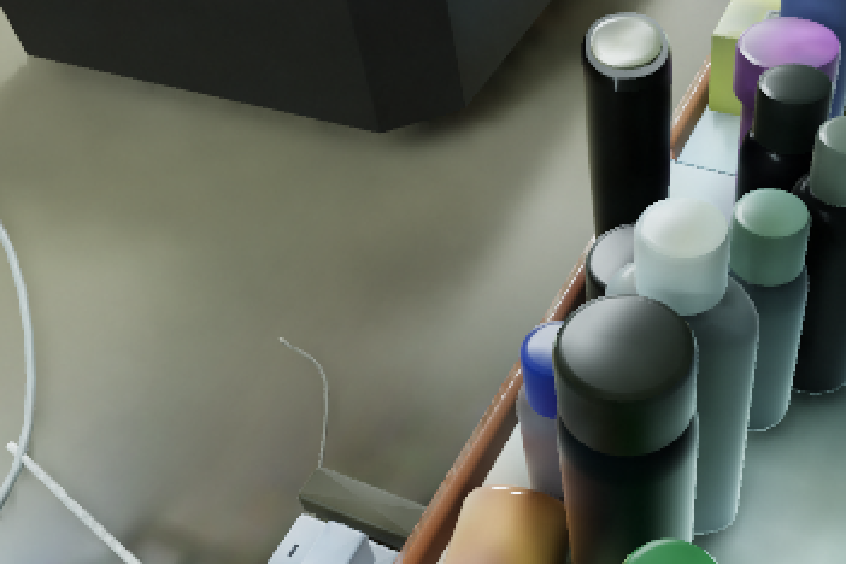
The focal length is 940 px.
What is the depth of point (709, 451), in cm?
46.0
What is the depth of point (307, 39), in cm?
87.4
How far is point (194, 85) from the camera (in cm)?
99.5
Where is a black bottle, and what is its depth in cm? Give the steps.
Pixel: (630, 61)
Endpoints: (586, 127), (672, 122)
Span in pixels = sqrt((672 - 586)^2 + (127 - 122)^2) = 86 px
Actual span: about 4.8 cm
Depth = focal length * actual span / span in pixels = 940 * 4.8 / 86 = 52.5 cm
